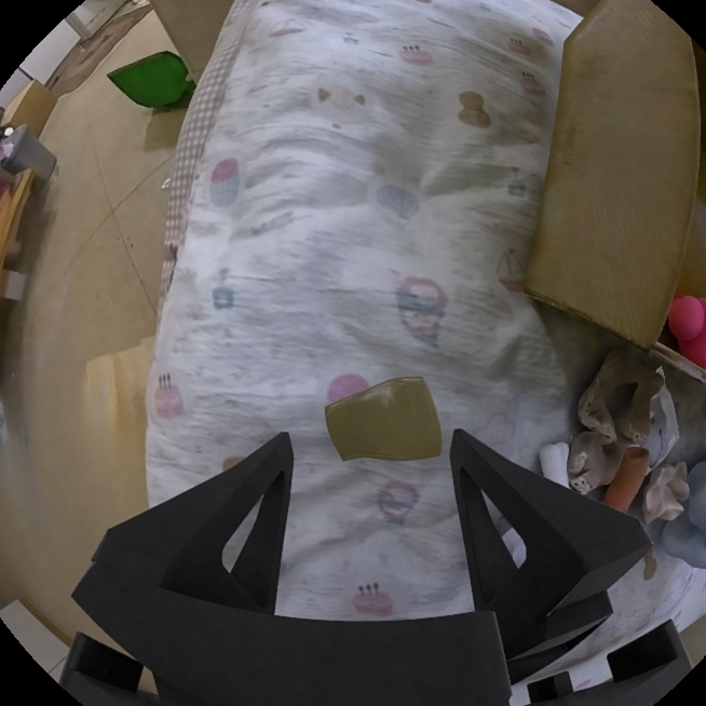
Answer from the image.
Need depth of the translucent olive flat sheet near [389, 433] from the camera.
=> It's 13.0 centimetres away.
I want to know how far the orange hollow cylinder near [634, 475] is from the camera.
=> It's about 11.6 centimetres away.
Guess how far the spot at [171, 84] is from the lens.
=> Estimated at 56.7 centimetres.
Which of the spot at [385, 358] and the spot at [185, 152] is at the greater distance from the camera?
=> I think the spot at [185, 152].
